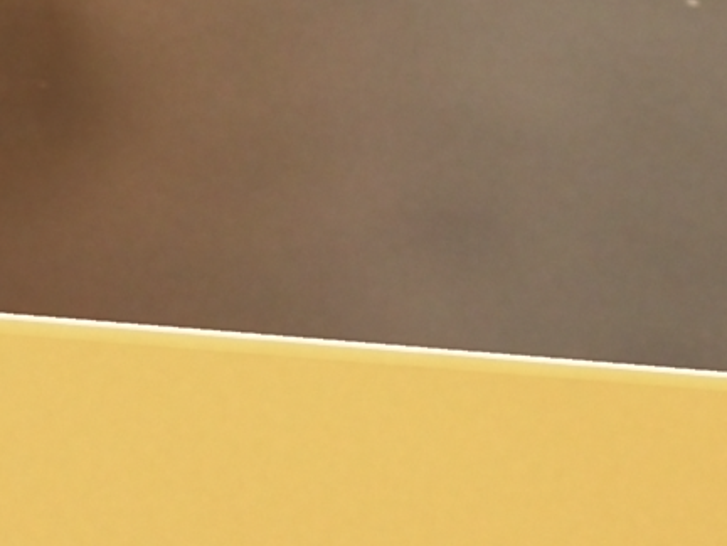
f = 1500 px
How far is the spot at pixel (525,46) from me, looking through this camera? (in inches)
21.8 inches

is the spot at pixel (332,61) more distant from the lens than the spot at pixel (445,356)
yes

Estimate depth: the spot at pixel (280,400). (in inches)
7.8 inches

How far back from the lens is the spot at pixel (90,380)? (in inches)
7.5 inches

